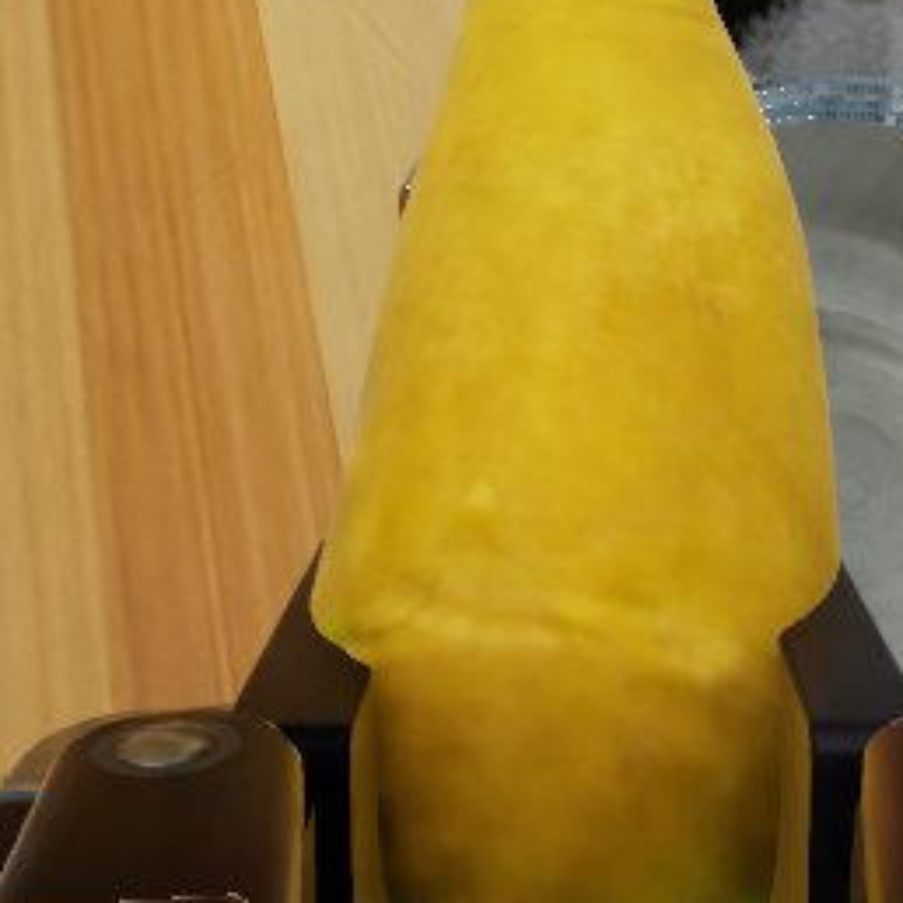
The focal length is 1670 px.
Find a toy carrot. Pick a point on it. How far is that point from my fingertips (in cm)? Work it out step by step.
Where the fingertips would meet: at (571, 659), depth ≈ 12.4 cm
Toy carrot: at (593, 194), depth ≈ 11.7 cm
Ahead = object depth - fingertip depth = 11.7 - 12.4 = -0.7 cm
Right of the fingertips ≈ 0.1 cm
Down from the fingertips ≈ -3.4 cm
Total distance = √(ahead² + right² + down²) = √((-0.7)² + 0.1² + (-3.4)²) = 3.5 cm
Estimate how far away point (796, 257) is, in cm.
12.7
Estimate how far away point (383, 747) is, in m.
0.10
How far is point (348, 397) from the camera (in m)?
0.22
